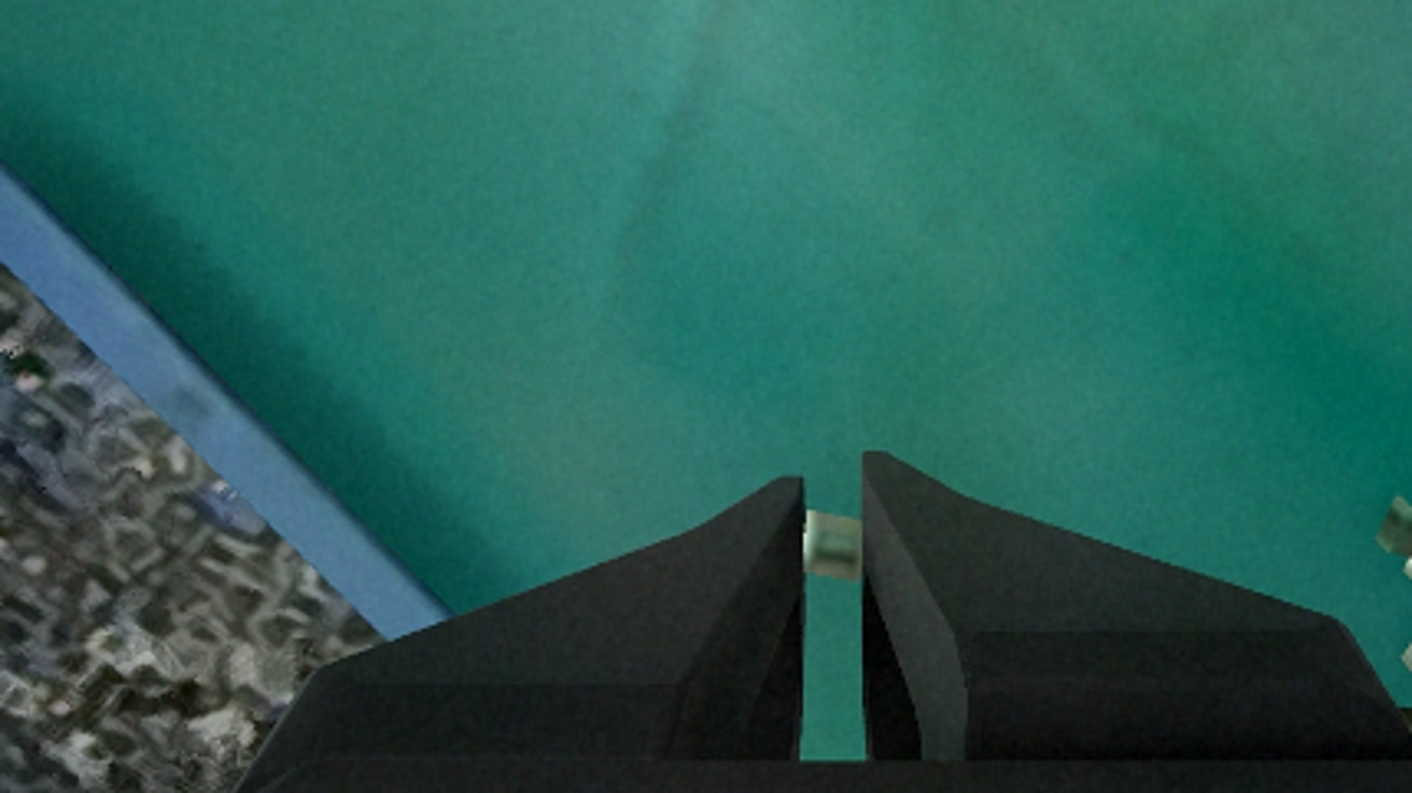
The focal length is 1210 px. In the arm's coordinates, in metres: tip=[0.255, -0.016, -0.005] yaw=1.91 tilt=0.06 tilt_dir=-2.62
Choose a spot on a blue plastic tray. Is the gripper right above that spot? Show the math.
Blue plastic tray: at (54, 261)
Spot straight below the gripper: (837, 413)
Offset right in the image ~ -0.086 m
Offset up in the image ~ 0.026 m
Image right, in the arm's axes = (cos(yaw), sin(yaw)) = (cos(1.91), sin(1.91)) = (-0.333, 0.943)
Image up, in the arm's axes = (-sin(yaw), cos(yaw)) = (-0.943, -0.333)
Move = offset right * image right + offset up * image up = -0.086 * (-0.333, 0.943) + 0.026 * (-0.943, -0.333) = (0.004, -0.090) m
Target = tip + move = (0.255, -0.016) + (0.004, -0.090) = (0.259, -0.106) m
Distance to move = sqrt(0.004**2 + (-0.090)**2) = 0.090 m
Lined up (within 0.02 m)? 0.090 >= 0.02, so no
